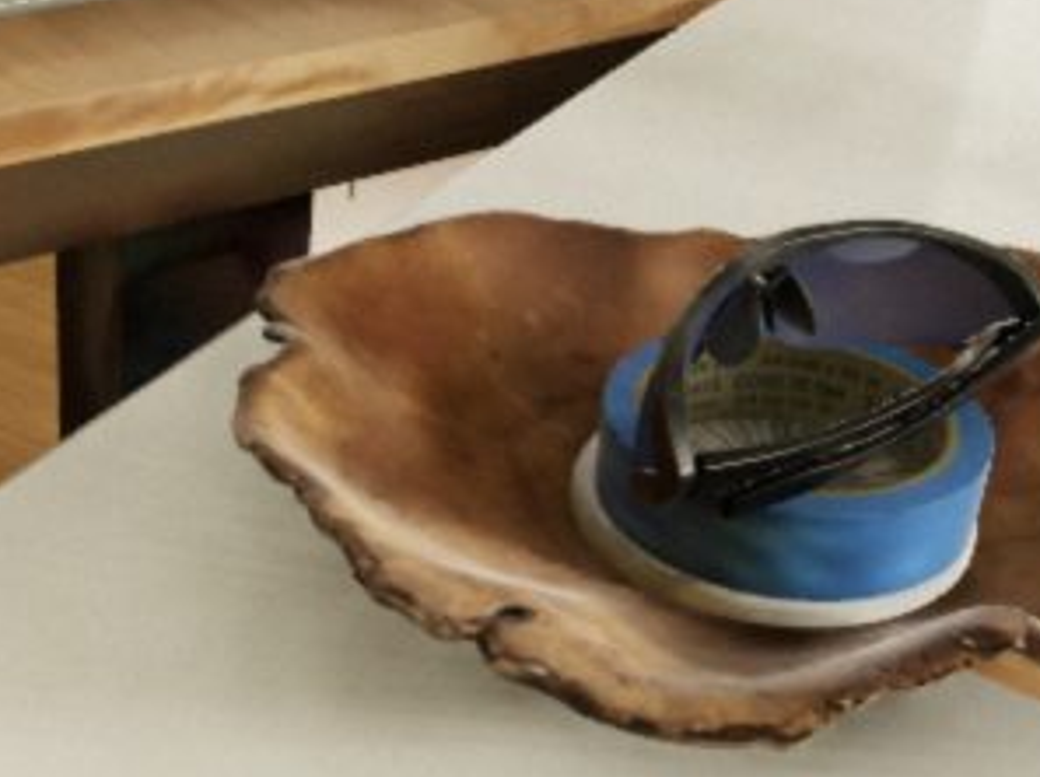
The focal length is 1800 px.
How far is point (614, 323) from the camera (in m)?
0.527
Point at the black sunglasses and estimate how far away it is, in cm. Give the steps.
Pixel: (863, 285)
Edges: (757, 242), (877, 457)
Size in the image = sqrt((877 - 757)^2 + (457 - 242)^2) = 246 px
Physical size ≈ 6.0 cm
Distance = focal length * physical size / size in the image = 1800 * 6.0 / 246 = 43.9 cm
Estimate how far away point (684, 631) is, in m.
0.424
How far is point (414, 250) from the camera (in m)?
0.523
